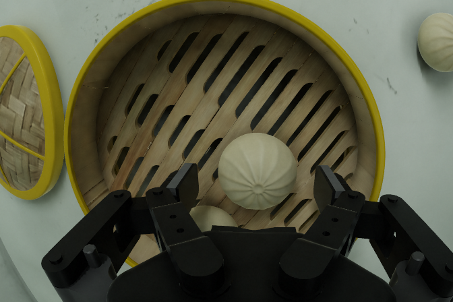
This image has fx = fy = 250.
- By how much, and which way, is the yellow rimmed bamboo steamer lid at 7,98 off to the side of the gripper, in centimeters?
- left 26.2 centimeters
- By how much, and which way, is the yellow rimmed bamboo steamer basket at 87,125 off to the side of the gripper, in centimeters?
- left 13.0 centimeters
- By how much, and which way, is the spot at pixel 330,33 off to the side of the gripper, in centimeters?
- right 5.8 centimeters
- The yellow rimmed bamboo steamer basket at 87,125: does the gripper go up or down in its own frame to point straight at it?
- up
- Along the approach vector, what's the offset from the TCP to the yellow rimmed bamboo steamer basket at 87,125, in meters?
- about 0.014 meters
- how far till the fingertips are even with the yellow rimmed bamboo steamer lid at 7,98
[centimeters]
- about 2.4 centimeters
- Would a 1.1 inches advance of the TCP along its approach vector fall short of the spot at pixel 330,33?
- yes
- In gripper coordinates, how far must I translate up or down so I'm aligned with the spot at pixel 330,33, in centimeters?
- up 9.7 centimeters
